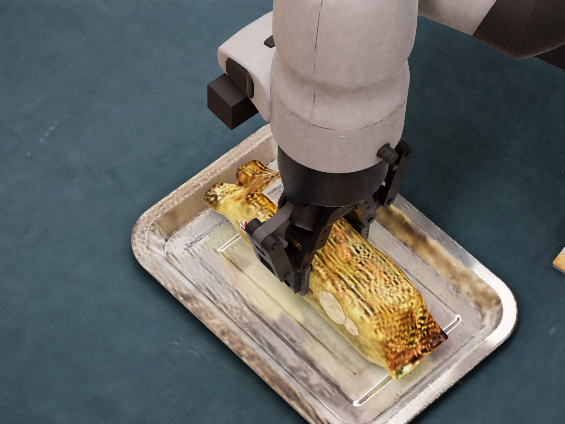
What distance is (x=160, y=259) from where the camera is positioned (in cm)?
136.7

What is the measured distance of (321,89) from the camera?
112.5 cm

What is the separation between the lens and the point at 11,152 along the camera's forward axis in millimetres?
1432

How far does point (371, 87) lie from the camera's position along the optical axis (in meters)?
1.123

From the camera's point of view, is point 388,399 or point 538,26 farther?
point 388,399

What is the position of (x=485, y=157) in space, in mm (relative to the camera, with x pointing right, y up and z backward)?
(158, 42, -1445)

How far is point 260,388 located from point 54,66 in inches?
13.26

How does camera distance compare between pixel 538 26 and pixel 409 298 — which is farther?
pixel 409 298

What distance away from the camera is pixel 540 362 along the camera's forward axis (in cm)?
133.9

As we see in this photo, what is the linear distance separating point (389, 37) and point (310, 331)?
0.320 m

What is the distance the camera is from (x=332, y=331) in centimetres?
134.6

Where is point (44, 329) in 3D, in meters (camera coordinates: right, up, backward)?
(-0.172, -0.085, -1.340)

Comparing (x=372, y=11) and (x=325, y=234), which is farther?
(x=325, y=234)

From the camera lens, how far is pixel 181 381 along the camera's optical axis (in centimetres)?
131.9

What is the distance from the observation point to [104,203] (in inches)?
55.40

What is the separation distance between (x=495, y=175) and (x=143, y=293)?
0.952 feet

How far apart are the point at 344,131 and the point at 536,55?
641 millimetres
